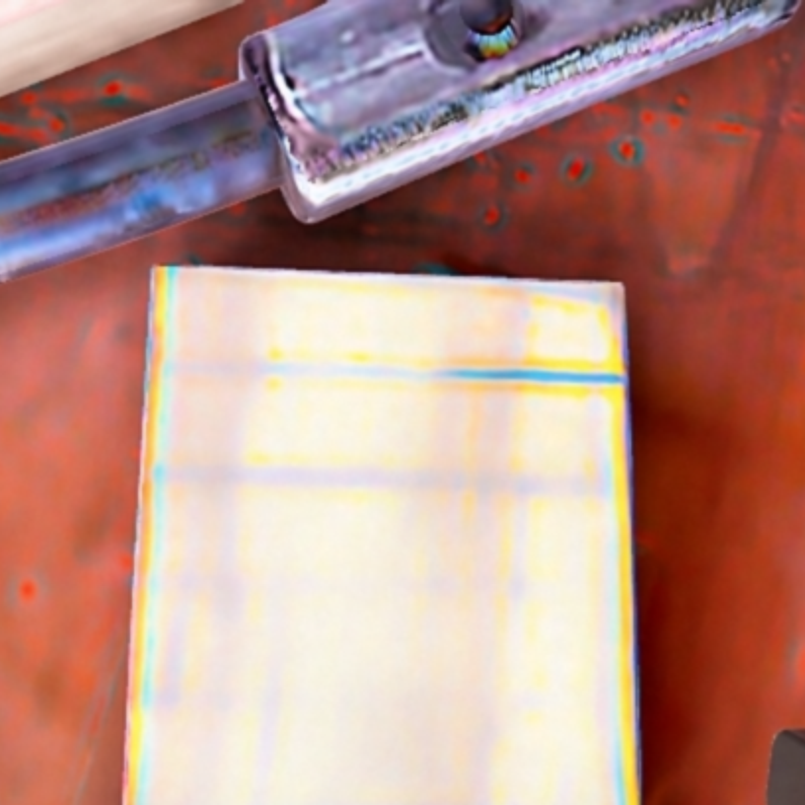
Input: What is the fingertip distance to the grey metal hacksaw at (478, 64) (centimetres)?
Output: 10.3 centimetres
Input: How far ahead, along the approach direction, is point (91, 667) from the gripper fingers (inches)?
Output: 1.9 inches
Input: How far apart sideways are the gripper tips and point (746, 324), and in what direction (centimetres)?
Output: Right 6.8 centimetres
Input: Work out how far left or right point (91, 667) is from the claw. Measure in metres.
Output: Left 0.043 metres
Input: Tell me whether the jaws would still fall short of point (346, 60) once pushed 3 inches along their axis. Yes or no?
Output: No
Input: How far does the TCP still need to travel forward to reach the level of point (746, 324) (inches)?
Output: 2.7 inches
